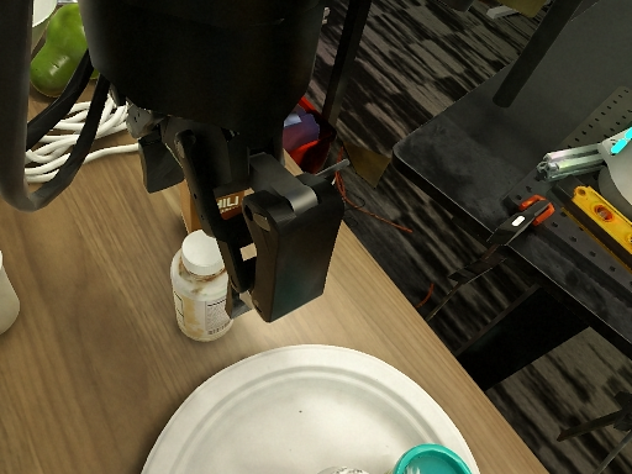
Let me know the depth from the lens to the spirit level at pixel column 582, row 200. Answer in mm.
547

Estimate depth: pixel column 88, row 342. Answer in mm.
325

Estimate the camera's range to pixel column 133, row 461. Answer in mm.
290

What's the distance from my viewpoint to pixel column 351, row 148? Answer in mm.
2037

